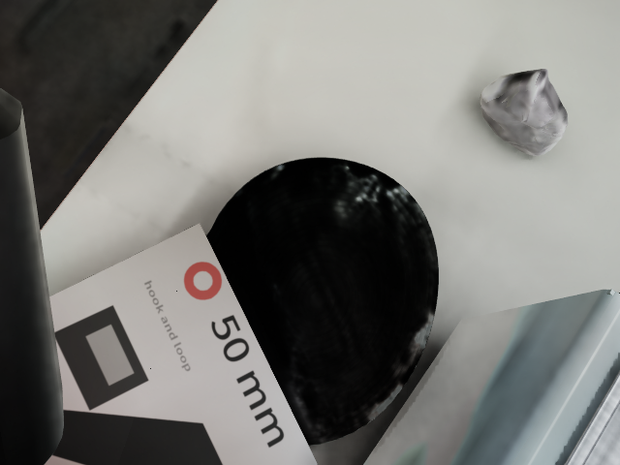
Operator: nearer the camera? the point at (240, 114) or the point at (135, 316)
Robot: The point at (135, 316).
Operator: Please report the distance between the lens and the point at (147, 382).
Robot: 51.3 centimetres.
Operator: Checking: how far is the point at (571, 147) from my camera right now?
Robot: 71.2 centimetres.
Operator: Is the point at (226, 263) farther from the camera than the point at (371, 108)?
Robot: No.
